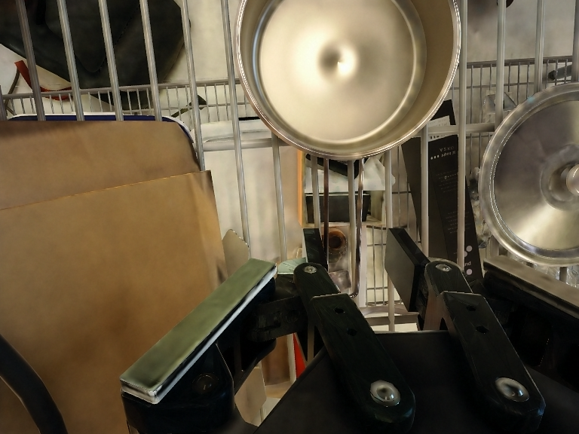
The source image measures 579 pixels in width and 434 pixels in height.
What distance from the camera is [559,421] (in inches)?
2.79

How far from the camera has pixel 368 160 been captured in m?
0.55

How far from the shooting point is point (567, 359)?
0.11 meters

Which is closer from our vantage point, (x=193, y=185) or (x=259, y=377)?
(x=193, y=185)

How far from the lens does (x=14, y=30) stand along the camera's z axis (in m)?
0.71

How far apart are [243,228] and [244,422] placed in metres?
0.12

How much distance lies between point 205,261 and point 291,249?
1.529 feet

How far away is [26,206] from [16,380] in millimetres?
50

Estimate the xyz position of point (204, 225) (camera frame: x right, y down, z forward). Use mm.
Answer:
(-42, 4, 176)

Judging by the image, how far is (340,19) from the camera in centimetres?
17.7

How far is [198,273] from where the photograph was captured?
0.17 metres

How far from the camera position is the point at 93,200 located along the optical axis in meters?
0.12

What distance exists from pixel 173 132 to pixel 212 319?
0.334 ft

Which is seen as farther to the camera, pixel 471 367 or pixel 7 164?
pixel 7 164

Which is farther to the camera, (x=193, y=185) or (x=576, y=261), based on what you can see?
(x=576, y=261)

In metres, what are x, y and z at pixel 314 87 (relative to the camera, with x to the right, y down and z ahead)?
(0.013, -0.066, 0.182)

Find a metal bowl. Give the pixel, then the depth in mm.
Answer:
(343, 59), 180 mm

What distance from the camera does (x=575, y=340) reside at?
0.10 m
